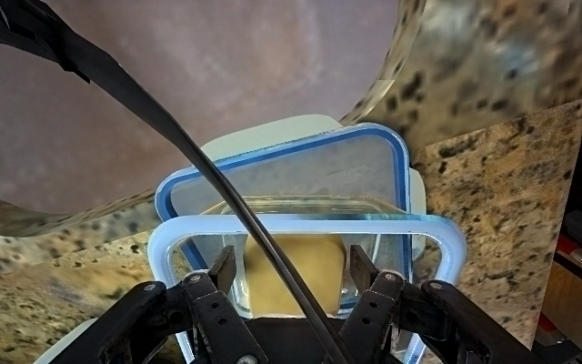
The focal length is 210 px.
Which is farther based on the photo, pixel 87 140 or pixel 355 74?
pixel 87 140

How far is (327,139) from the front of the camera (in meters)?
0.130

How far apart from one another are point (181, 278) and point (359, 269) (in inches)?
3.89

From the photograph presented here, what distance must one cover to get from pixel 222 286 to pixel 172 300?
2.8cm

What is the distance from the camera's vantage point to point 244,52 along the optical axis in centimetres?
32.3

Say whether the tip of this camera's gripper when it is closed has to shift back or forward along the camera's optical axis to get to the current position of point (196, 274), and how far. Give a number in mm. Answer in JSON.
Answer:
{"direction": "back", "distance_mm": 54}

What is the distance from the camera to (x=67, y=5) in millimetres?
296

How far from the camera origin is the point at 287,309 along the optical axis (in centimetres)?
15.8

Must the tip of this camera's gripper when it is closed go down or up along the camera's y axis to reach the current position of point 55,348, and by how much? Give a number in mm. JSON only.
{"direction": "down", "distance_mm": 91}

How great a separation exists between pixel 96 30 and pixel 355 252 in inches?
17.75

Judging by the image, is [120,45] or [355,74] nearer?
[355,74]

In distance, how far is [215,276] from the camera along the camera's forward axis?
0.360 ft

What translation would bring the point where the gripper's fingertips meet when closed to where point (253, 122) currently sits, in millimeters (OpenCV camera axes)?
(-56, -138, 154)

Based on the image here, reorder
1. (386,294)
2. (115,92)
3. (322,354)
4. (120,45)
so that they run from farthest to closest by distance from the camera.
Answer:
(120,45)
(386,294)
(322,354)
(115,92)

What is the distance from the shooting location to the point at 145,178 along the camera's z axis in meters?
0.245

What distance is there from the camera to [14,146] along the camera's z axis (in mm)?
227

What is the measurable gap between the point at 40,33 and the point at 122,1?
1.275 ft

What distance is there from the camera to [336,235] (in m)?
0.138

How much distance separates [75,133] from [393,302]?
1.318 ft

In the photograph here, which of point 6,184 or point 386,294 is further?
point 6,184

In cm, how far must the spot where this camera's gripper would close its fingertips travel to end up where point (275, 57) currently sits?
29.3

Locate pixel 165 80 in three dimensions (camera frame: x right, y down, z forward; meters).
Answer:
(-0.200, -0.161, 0.339)

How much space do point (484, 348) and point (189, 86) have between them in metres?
0.409

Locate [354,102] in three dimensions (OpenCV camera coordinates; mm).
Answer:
(53, -67, 179)

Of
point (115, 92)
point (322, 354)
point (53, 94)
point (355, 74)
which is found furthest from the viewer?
point (53, 94)

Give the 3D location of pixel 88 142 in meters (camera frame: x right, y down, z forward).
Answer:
(-0.280, -0.055, 0.296)

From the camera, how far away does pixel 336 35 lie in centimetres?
26.9
